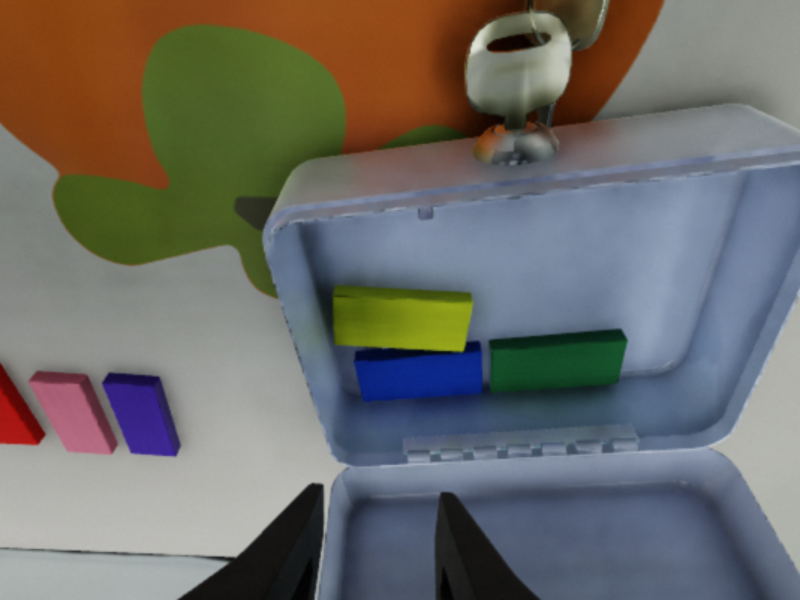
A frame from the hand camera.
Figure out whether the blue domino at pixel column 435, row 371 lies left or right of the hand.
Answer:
right
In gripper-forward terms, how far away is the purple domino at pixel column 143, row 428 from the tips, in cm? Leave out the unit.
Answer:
8.5
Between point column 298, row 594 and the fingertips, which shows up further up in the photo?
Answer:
The fingertips.
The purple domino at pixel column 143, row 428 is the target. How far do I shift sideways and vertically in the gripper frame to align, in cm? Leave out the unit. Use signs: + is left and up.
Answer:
[10.5, -4.1]
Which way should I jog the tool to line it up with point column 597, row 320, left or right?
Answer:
right
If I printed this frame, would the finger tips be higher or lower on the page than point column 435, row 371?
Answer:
Lower.
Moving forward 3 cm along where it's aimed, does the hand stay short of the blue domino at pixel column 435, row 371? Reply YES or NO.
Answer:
YES.
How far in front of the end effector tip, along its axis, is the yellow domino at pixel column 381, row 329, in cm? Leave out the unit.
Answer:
6.6
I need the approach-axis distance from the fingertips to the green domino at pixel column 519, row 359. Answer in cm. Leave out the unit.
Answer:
6.9
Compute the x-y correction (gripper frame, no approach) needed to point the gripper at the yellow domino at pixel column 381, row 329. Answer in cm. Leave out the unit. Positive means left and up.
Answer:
[0.3, 1.5]
